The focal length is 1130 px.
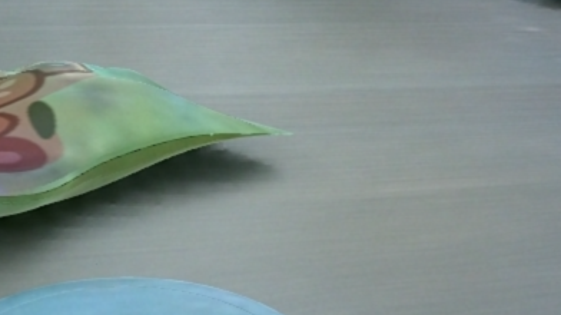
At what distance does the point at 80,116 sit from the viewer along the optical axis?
0.887 ft

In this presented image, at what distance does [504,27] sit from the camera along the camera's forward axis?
48.4 centimetres

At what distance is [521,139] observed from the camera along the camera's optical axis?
0.348 meters

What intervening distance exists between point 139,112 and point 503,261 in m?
0.095

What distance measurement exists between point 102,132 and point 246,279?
2.04 inches

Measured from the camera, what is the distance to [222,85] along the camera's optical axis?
383 mm

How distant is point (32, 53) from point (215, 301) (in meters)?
0.199

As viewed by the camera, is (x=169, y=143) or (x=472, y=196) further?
(x=472, y=196)

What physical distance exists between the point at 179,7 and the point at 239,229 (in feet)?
0.753

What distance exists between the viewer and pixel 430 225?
0.282 m

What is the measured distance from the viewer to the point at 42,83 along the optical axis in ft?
0.925

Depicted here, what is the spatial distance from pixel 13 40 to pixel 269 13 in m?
0.116

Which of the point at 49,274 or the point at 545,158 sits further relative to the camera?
the point at 545,158

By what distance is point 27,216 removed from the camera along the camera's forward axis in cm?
27.2

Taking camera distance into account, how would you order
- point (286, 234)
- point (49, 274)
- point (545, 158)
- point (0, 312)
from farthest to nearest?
point (545, 158) > point (286, 234) > point (49, 274) > point (0, 312)

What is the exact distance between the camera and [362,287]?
0.249 meters

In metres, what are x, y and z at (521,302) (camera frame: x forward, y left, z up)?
(0.246, -0.052, -0.031)

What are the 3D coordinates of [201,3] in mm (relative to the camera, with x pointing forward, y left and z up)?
(495, 35, 68)

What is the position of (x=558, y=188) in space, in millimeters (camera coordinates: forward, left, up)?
(311, -76, -8)

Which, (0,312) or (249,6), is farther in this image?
(249,6)

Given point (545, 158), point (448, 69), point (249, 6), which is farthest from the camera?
point (249, 6)

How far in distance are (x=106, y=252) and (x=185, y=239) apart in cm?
2.0

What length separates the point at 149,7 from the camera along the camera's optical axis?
1.580ft
